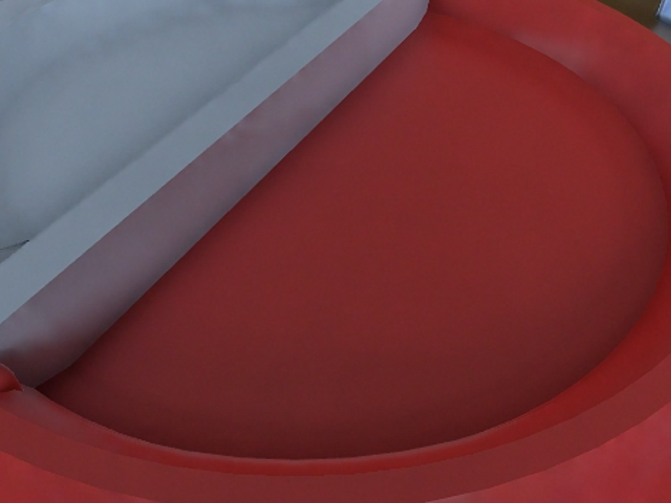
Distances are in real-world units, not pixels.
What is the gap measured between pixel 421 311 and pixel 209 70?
0.123ft

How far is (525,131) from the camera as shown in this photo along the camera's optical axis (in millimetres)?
68

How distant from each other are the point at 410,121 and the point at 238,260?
0.088 feet

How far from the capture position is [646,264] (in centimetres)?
5.3

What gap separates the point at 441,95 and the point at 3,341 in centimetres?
5.2

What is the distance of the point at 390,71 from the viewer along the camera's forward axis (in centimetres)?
7.6

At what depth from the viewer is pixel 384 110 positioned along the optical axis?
0.07 meters

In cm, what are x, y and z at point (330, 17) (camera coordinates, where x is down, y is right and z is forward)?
(-2.5, -0.1, 6.9)

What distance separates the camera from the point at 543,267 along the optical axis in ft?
0.18

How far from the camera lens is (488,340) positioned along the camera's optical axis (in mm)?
49

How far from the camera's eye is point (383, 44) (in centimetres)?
7.7

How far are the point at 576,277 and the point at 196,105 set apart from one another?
0.04 m

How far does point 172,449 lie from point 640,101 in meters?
0.06

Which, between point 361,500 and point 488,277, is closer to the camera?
point 361,500

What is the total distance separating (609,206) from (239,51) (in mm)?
43

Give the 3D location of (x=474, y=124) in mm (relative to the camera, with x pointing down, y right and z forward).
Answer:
(-14, 15, 69)

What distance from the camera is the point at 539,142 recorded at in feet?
0.22

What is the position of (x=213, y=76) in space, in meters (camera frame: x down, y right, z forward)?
(-0.019, -0.013, 0.069)

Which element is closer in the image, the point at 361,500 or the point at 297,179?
the point at 361,500

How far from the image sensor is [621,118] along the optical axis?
68mm
